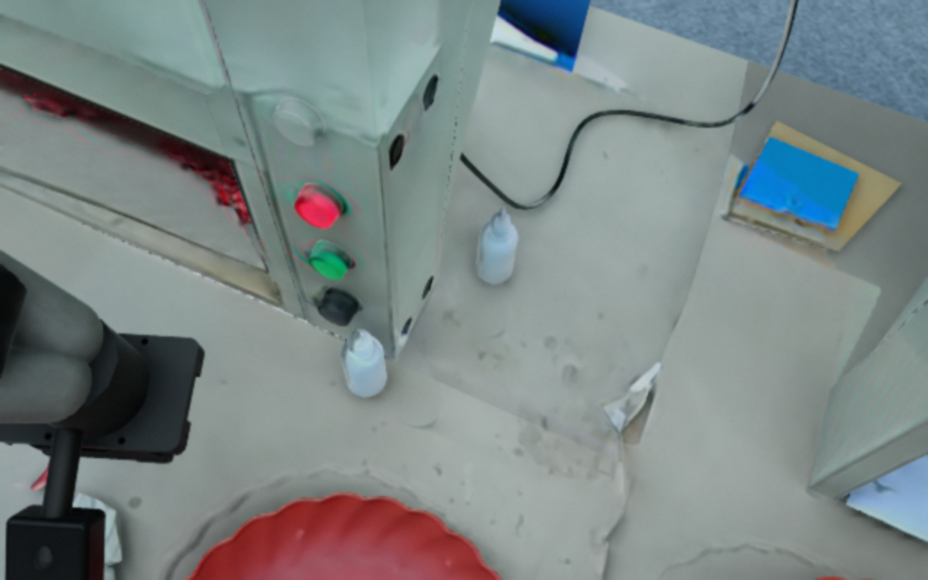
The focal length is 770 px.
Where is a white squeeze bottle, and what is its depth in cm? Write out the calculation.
Location: (495, 268)
Edges: (477, 249), (514, 256)
Apparent size = √((514 − 477)² + (256 − 249)²) = 38 px
Physical size ≈ 3.2 cm
Depth = focal length × physical size ÷ apparent size = 770 × 3.2 ÷ 38 = 64.8 cm
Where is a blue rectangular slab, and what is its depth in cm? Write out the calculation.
Location: (780, 186)
Edges: (754, 167), (846, 205)
Apparent size = √((846 − 754)² + (205 − 167)²) = 100 px
Physical size ≈ 9.1 cm
Depth = focal length × physical size ÷ apparent size = 770 × 9.1 ÷ 100 = 70.1 cm
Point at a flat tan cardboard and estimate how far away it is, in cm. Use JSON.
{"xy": [866, 203], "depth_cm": 73.5}
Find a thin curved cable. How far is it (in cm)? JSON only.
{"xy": [782, 45], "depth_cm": 54.5}
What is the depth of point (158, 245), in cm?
67.7
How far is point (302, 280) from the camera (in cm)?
58.8
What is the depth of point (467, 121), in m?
0.561
